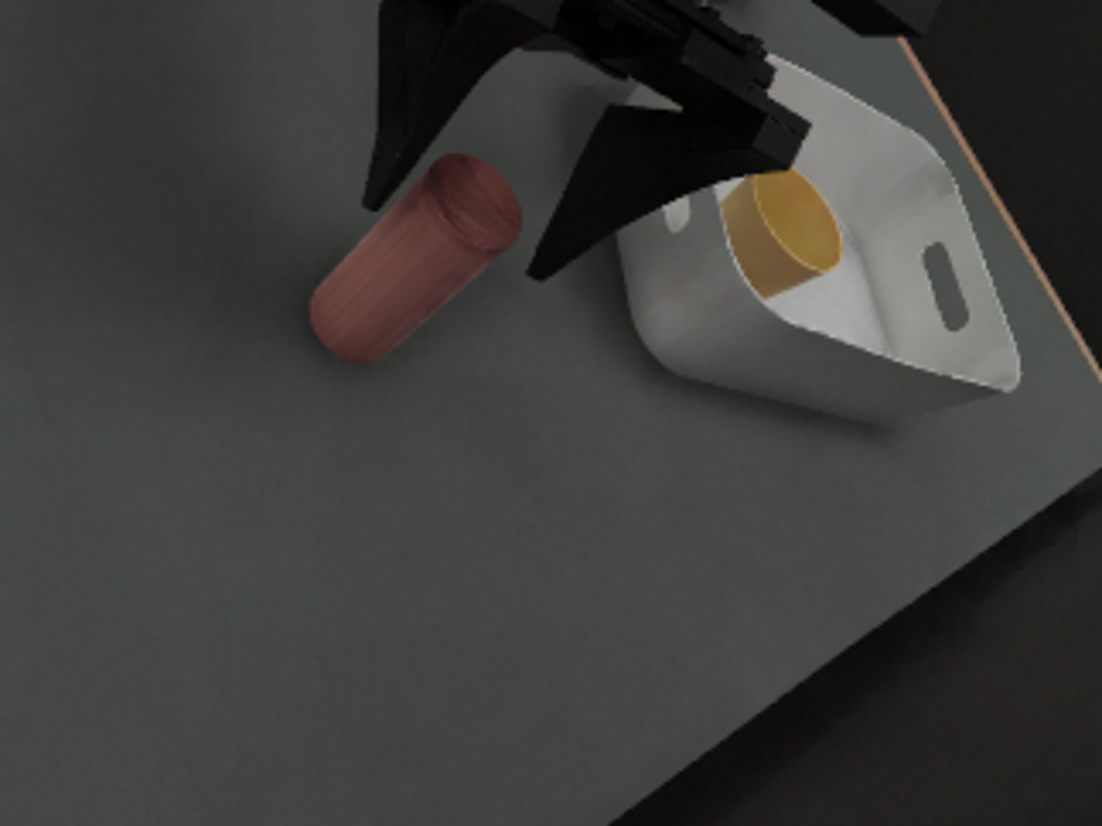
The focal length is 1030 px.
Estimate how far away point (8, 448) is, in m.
0.36
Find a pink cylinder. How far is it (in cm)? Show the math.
Position in the image: (441, 250)
Opposite edges: (378, 225), (450, 296)
Size in the image = √((450 - 378)² + (296 - 225)²) = 101 px
Actual size ≈ 4.1 cm
Distance = focal length · actual size / size in the image = 1030 · 4.1 / 101 = 41.8 cm
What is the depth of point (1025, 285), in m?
0.98
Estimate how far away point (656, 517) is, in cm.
54.1
